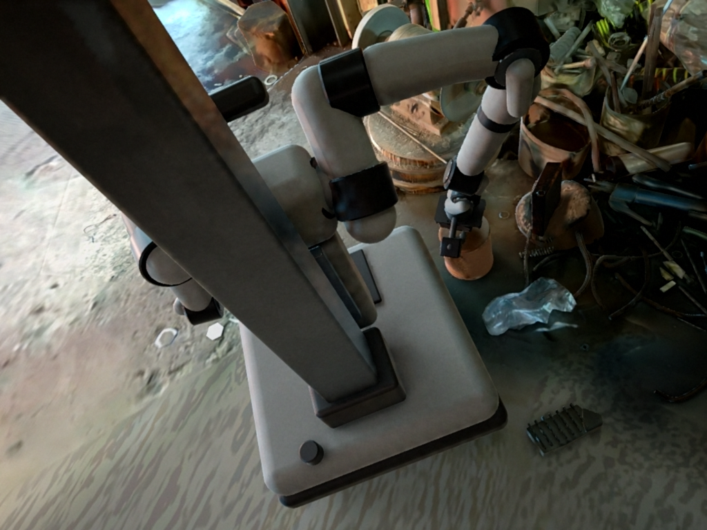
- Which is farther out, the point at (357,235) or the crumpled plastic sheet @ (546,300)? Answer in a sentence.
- Checking the point at (357,235) against the crumpled plastic sheet @ (546,300), the farther from the camera turns out to be the crumpled plastic sheet @ (546,300).
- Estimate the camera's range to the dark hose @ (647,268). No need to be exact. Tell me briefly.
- The dark hose @ (647,268) is at a depth of 1.11m.
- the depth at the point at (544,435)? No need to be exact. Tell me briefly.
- The point at (544,435) appears at a camera distance of 0.97m.
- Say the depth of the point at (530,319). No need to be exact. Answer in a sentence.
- From the viewpoint of this photo, the point at (530,319) is 1.12m away.
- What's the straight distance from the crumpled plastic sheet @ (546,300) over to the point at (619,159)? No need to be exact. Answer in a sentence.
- Measured in 3D, the distance from the crumpled plastic sheet @ (546,300) to the point at (619,159) is 0.42m.
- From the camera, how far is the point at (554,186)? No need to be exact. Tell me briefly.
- The point at (554,186) sits 1.12m from the camera.
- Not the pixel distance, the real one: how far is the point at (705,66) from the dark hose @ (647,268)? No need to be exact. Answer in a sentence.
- The actual distance between the point at (705,66) and the dark hose @ (647,268) is close to 0.48m.
